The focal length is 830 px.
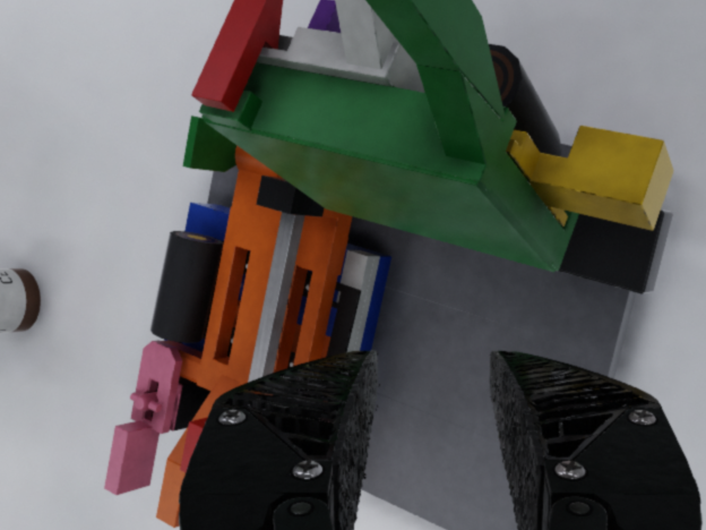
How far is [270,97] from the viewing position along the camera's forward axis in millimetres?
245

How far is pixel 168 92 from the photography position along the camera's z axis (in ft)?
1.545

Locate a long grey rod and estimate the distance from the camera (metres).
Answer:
(266, 328), 0.346 metres

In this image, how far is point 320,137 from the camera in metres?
0.231

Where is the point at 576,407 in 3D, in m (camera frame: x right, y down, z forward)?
(0.042, 0.027, 0.154)

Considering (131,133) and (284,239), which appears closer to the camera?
(284,239)

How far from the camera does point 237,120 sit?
0.788 ft

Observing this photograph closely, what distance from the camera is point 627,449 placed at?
0.138m

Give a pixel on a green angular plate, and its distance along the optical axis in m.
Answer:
(387, 151), 0.219 m

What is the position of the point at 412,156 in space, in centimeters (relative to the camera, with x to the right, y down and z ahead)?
(1.5, -2.8, 21.5)

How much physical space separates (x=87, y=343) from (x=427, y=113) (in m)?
0.352

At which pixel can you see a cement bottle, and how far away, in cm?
[5,301], 51.2 cm

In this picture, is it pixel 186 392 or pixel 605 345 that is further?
pixel 186 392

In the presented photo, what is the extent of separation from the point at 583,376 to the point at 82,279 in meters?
0.400

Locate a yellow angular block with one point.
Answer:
[635, 172]

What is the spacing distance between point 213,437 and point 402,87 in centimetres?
12.0

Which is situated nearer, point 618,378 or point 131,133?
point 618,378

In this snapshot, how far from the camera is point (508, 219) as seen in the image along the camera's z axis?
0.225 metres

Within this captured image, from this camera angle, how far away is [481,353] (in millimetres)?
349

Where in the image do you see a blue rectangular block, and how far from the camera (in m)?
[359,272], 0.360 m

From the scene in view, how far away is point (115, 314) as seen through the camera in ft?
1.623

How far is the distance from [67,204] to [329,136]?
1.092ft
